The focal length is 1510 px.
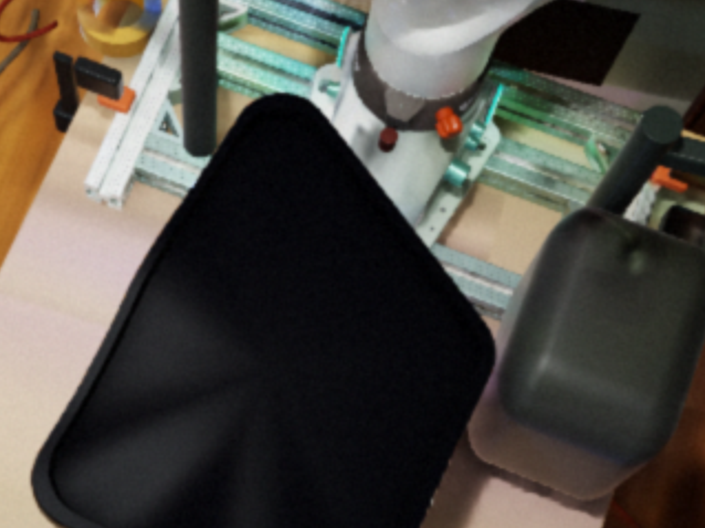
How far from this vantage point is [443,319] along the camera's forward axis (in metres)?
1.201

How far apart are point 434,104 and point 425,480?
35.2 cm

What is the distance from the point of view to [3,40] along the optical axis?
2.305m

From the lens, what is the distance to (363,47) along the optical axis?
1.332m

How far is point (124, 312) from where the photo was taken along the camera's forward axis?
116.0 cm

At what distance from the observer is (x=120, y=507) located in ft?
3.698

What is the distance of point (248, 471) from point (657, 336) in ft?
1.120

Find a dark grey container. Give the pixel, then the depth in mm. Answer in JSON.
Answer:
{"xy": [635, 352], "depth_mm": 1205}

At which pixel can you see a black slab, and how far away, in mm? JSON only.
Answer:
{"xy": [308, 374], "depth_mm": 1171}

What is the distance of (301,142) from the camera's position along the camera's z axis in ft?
4.065

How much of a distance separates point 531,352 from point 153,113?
18.19 inches

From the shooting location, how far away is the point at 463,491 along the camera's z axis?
1.389 meters

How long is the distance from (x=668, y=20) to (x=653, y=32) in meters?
0.034

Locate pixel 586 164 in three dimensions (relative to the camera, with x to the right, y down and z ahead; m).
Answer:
(0.229, -0.097, 1.512)

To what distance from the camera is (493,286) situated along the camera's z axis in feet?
4.697

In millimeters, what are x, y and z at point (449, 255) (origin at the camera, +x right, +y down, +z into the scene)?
(90, -8, 1425)
